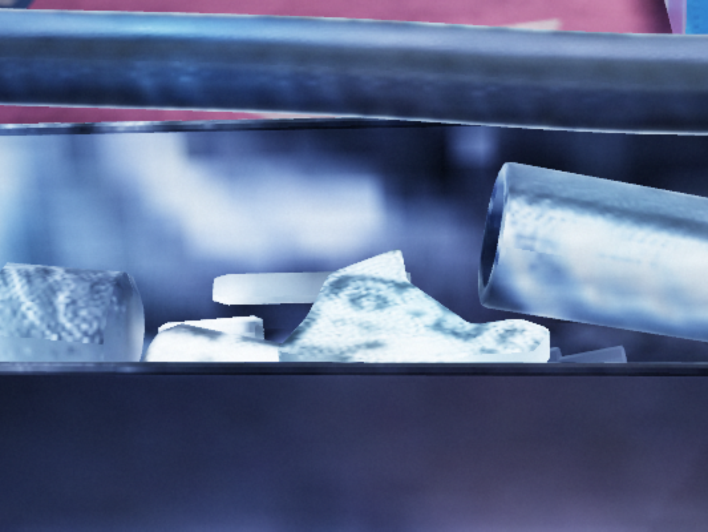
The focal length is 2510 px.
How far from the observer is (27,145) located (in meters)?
0.54

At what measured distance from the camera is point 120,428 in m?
0.47

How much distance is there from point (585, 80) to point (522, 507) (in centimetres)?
8.4

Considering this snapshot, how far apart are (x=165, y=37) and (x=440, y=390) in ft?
0.28

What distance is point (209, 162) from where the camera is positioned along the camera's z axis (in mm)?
536

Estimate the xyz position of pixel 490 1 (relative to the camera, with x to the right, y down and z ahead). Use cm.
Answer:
(4.7, -9.0, 85.8)

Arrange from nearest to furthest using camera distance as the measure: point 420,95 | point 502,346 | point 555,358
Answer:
point 420,95 → point 502,346 → point 555,358

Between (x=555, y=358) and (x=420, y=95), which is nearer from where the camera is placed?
(x=420, y=95)

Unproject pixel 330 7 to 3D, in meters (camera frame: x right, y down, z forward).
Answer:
(-0.008, -0.089, 0.860)

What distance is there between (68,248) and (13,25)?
8.5cm

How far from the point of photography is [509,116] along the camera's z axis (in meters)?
0.46

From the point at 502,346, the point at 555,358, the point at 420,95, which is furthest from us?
the point at 555,358

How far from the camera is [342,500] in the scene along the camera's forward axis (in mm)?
482

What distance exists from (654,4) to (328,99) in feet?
1.33

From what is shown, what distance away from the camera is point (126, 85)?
468 millimetres

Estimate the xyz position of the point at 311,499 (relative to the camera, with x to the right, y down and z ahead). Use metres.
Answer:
(-0.008, 0.045, 0.482)

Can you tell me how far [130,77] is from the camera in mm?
467

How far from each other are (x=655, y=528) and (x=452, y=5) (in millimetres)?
401

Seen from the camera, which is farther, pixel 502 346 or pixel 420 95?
pixel 502 346

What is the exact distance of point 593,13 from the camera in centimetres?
84.9

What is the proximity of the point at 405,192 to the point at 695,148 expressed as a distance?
6.2 cm

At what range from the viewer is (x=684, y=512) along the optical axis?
0.48 metres

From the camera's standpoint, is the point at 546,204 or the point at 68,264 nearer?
the point at 546,204
